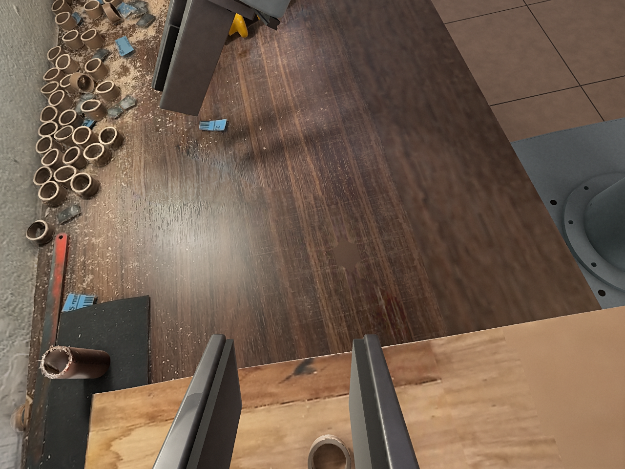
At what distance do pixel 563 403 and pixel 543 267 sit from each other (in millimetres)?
140

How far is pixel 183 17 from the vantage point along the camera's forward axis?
0.754 feet

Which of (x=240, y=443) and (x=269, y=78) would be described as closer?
(x=240, y=443)

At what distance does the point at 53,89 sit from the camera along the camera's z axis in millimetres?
396

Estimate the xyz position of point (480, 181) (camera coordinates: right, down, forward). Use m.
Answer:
(0.149, -0.047, 0.308)

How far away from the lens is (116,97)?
0.384 metres

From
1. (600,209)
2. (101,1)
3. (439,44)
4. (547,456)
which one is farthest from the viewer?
(600,209)

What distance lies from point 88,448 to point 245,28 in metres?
0.405

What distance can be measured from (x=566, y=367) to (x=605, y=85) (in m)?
1.501

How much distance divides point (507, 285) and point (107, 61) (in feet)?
1.588

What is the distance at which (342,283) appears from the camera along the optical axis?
0.934 ft

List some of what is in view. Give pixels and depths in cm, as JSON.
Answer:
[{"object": "brown ring", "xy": [100, 68], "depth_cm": 38.9}, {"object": "blue scrap", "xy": [79, 303], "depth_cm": 29.7}, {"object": "hacksaw blade", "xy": [52, 290], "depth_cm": 30.2}]

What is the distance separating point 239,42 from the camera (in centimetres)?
40.2

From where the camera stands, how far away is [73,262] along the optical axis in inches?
12.37

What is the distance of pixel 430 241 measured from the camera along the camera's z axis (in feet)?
0.955

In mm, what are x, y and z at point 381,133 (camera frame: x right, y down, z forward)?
(67, -98, 336)

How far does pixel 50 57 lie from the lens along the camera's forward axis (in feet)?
1.346

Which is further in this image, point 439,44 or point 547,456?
point 439,44
